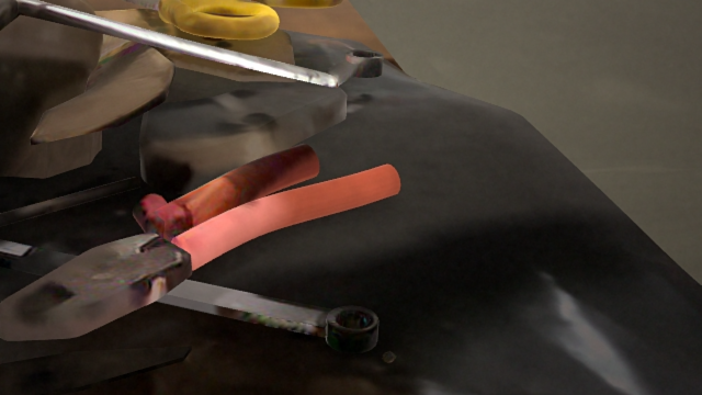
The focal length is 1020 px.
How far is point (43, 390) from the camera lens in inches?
12.12

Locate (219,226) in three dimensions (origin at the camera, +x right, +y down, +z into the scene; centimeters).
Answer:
(-4.9, 1.1, 38.3)

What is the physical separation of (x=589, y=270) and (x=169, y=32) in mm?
248

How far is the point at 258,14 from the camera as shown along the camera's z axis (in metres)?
0.503

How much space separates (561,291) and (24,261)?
200 millimetres

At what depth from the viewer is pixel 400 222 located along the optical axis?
42.9cm

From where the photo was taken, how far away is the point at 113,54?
460 mm

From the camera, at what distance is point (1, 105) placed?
43.8 cm

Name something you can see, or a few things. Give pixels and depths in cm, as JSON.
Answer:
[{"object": "ring wrench", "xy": [359, 326], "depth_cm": 35.3}, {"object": "long silver wrench", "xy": [10, 9], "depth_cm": 39.9}, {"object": "thin dark rod", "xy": [111, 187], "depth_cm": 43.6}, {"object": "orange handled pliers", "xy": [82, 293], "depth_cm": 34.2}]

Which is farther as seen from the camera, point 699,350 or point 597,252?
point 597,252

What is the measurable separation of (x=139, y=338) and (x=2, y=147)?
146mm

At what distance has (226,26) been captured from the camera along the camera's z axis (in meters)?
0.494

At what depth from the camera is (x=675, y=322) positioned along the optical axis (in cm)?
37.0

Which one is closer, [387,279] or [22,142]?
[387,279]

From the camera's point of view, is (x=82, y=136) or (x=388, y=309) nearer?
(x=388, y=309)

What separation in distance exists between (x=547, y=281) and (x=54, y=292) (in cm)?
18.2

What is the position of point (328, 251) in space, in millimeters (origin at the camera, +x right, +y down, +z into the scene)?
(-9, 22, 404)

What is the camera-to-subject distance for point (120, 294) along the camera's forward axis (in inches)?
13.48
